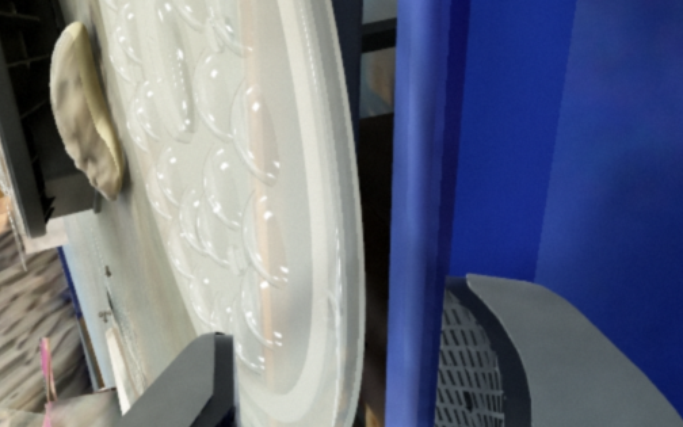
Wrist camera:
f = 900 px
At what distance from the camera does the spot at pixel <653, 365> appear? 20.7 cm
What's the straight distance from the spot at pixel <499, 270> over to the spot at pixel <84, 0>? 25.9 cm
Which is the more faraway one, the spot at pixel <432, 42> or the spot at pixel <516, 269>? the spot at pixel <516, 269>
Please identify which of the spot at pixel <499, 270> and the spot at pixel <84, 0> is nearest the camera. the spot at pixel <499, 270>
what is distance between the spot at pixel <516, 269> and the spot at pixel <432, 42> 5.0 cm
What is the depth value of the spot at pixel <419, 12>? 14.0 cm
